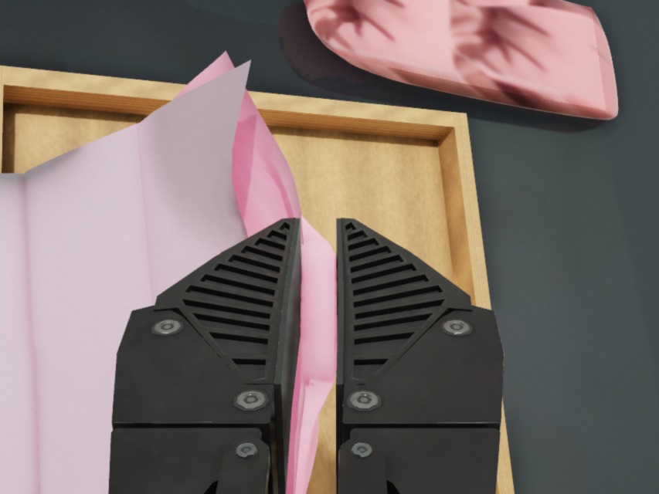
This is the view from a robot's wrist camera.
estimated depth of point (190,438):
12cm
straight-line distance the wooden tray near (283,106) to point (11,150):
12cm
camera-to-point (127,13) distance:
36cm
